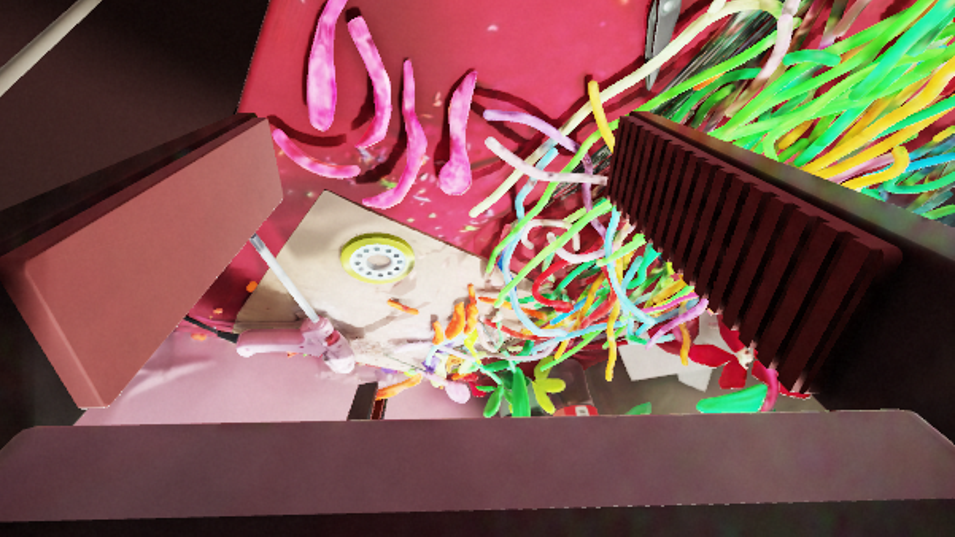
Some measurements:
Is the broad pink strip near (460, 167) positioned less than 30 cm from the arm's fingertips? yep
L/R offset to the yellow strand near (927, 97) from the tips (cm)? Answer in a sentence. Relative to the jaws, the side-to-side position of the yellow strand near (927, 97) is 25.5 cm to the right.
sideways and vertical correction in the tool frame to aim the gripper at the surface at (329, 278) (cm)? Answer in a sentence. The alignment correction needed for the surface at (329, 278) in the gripper's frame is 10.7 cm to the left and 18.9 cm down.
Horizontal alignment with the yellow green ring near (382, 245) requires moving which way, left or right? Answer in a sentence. Relative to the gripper, the yellow green ring near (382, 245) is on the left.
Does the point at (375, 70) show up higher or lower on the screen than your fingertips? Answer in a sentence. The point at (375, 70) is higher in the picture.
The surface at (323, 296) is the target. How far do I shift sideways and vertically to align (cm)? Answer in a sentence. To point right at the surface at (323, 296), I need to shift 11.9 cm to the left and 21.6 cm down.
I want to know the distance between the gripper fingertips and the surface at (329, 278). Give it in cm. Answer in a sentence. The distance separating the surface at (329, 278) from the fingertips is 31.2 cm.
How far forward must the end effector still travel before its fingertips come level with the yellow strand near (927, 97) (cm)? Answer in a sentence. The forward distance from the fingertips along the tool axis to the yellow strand near (927, 97) is 10.5 cm.
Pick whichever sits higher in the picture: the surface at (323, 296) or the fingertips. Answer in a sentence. In the picture, the fingertips appear higher than the surface at (323, 296).
